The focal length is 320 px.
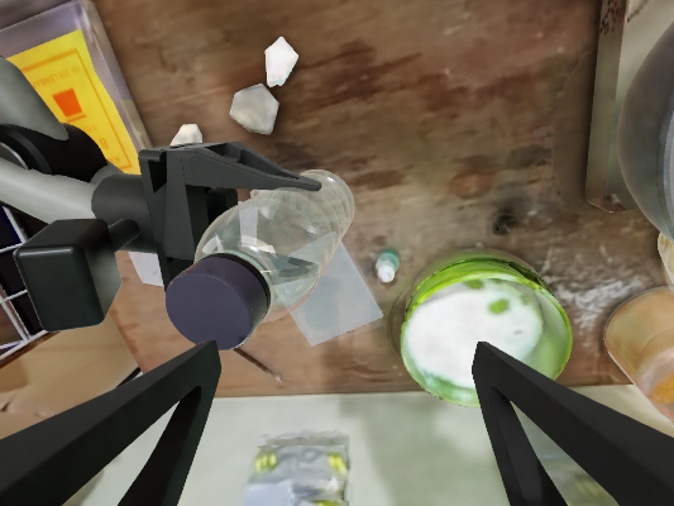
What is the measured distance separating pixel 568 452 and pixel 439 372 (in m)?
0.301

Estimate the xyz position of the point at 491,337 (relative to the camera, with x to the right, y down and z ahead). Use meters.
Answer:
(0.168, 0.091, 0.332)

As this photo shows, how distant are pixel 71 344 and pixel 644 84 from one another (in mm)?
698

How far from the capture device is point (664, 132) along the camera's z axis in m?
0.136

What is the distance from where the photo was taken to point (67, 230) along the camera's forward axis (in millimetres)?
158

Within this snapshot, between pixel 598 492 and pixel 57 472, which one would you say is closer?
pixel 57 472

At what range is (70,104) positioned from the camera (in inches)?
13.54

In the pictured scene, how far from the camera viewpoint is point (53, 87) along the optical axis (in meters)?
0.340

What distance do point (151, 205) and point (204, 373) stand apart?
0.473 feet

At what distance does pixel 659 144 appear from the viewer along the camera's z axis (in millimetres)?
140

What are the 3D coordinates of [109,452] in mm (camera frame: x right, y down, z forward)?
(-44, 39, 66)

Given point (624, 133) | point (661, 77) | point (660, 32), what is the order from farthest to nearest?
point (660, 32) > point (624, 133) > point (661, 77)

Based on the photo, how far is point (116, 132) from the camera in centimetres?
34.7

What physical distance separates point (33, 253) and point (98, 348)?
508 mm

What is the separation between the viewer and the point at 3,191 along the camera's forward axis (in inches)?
8.26

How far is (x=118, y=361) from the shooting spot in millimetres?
582

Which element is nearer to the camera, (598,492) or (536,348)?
(598,492)
